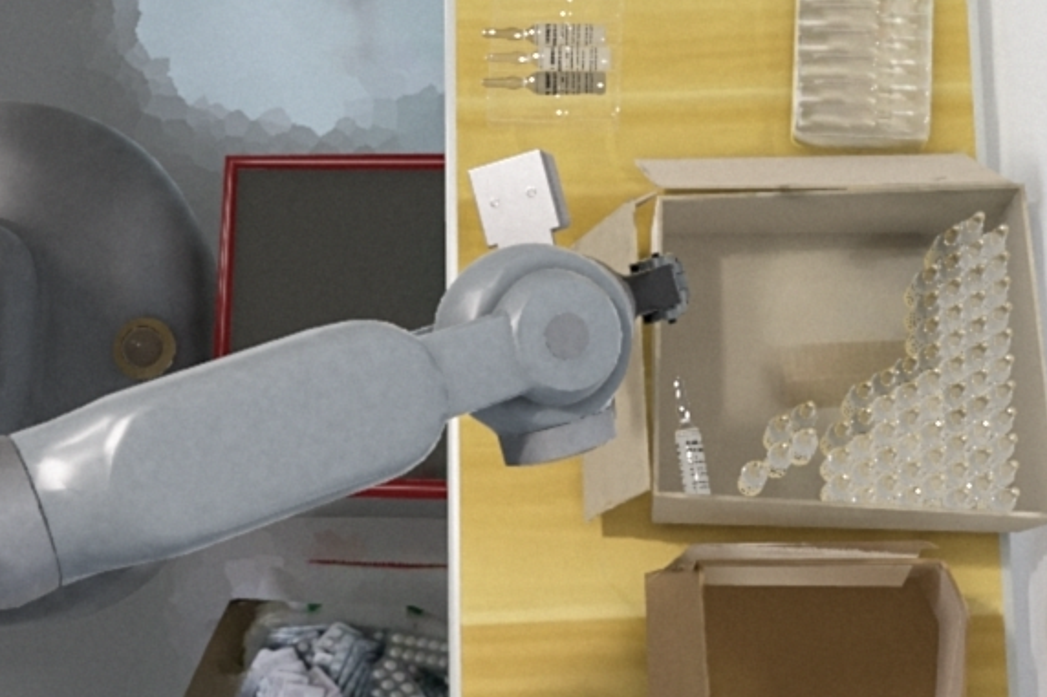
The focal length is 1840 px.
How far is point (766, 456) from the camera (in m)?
1.325
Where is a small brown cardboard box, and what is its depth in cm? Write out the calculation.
Pixel: (808, 663)
Opposite edges: (648, 659), (967, 659)
Span in pixels = 967 − 648 = 319 px
Actual span ≈ 21.0 cm
Depth = focal length × actual span ÷ span in pixels = 1840 × 21.0 ÷ 319 = 121.1 cm
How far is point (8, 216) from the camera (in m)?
1.887
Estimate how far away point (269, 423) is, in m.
0.796
